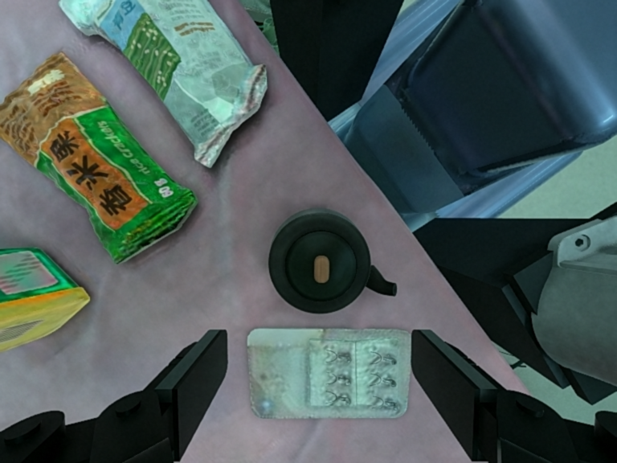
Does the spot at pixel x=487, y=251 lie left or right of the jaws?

Right

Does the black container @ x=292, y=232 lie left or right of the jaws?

Left

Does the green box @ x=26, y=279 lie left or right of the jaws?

Left

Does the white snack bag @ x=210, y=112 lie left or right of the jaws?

Left

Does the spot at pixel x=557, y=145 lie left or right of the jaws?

Right

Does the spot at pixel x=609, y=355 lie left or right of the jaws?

Right

